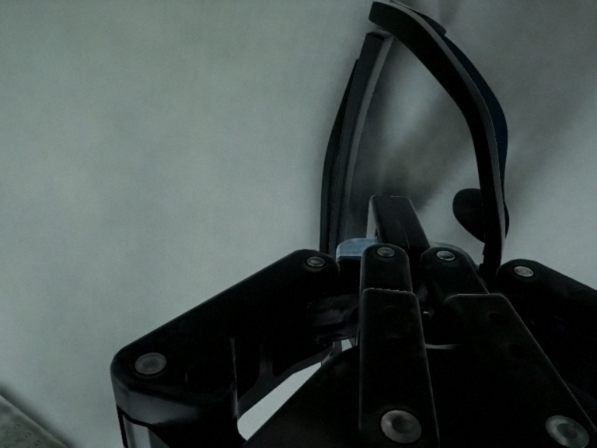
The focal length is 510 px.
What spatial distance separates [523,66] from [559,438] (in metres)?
0.117

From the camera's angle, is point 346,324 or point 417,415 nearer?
point 417,415

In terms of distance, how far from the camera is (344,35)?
0.498 feet

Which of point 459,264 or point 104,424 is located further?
point 104,424

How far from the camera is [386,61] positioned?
155mm

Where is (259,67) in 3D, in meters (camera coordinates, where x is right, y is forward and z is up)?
(-0.012, 0.157, 0.049)

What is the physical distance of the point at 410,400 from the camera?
0.081 m

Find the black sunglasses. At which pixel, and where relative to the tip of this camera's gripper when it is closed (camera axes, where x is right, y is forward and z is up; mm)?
(462, 88), offset (9, -52, 32)

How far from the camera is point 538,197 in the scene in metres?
0.174

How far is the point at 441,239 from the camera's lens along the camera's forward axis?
0.183 metres

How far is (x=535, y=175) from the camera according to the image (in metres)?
0.170

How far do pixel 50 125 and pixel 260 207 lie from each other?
0.245 ft

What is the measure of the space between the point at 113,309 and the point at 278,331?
101mm

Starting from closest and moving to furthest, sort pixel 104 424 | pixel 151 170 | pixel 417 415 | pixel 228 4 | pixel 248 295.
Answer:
pixel 417 415, pixel 248 295, pixel 228 4, pixel 151 170, pixel 104 424

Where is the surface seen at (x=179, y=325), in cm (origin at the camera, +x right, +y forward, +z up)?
(-2.4, 10.1, -2.0)

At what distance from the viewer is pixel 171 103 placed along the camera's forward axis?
0.535 feet

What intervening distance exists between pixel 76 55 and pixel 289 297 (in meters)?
0.105

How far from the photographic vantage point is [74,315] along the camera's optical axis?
204 mm
